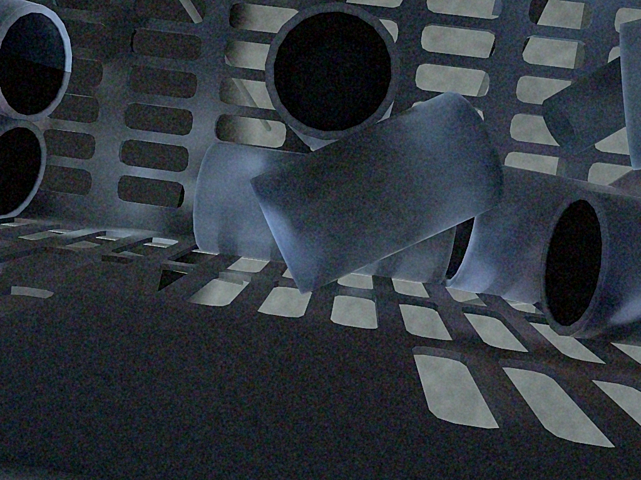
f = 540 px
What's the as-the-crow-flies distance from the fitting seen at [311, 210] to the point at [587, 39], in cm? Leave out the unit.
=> 14.7
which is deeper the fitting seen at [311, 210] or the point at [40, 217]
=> point at [40, 217]
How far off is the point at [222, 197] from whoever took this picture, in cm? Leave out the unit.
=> 18.4
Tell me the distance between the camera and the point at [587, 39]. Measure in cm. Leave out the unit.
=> 21.3
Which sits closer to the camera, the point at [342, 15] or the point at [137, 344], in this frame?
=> point at [137, 344]
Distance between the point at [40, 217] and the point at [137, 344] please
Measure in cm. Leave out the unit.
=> 15.2
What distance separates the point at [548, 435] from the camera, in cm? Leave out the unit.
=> 8.6
